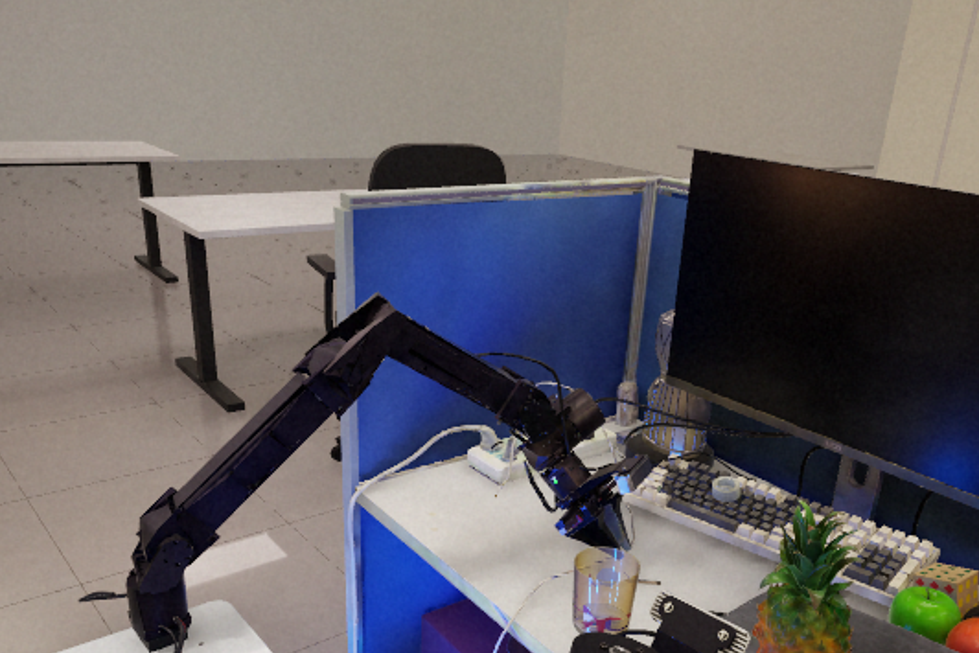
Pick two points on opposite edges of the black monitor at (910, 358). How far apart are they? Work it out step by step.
Actual size ≈ 36.2 cm
Edges: (892, 474), (937, 187)
Size in pixels = √((937 − 892)² + (474 − 187)²) = 291 px
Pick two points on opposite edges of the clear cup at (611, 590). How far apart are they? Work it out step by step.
Actual size ≈ 7.7 cm
Edges: (572, 590), (636, 590)
Size in pixels = 636 − 572 = 64 px
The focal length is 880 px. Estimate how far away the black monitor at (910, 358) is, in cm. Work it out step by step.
Depth = focal length × actual size / size in pixels = 880 × 36.2 / 291 = 109.5 cm
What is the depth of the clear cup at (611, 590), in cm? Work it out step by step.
Depth = focal length × actual size / size in pixels = 880 × 7.7 / 64 = 105.9 cm
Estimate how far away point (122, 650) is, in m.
0.99
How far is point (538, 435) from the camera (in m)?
1.13
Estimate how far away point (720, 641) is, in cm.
59.0
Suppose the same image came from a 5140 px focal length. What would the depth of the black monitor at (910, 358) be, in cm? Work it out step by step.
Depth = focal length × actual size / size in pixels = 5140 × 36.2 / 291 = 639.4 cm
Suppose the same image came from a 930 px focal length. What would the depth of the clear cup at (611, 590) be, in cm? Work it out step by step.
Depth = focal length × actual size / size in pixels = 930 × 7.7 / 64 = 111.9 cm
